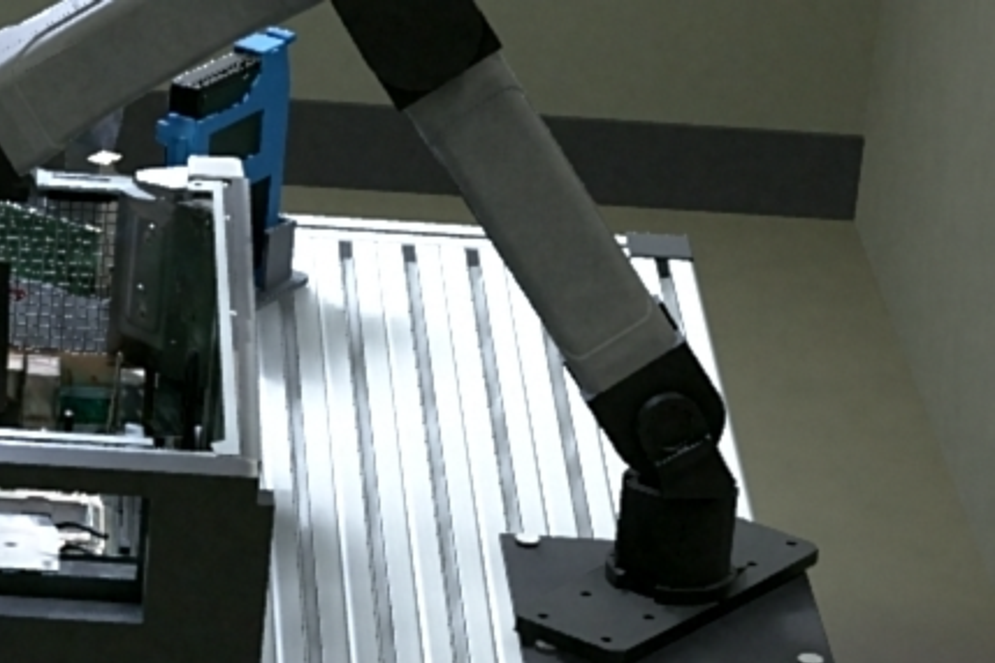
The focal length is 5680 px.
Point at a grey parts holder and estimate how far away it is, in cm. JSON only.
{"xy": [281, 249], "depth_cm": 340.8}
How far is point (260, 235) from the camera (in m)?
3.400
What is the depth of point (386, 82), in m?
2.835
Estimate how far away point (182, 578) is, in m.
2.729
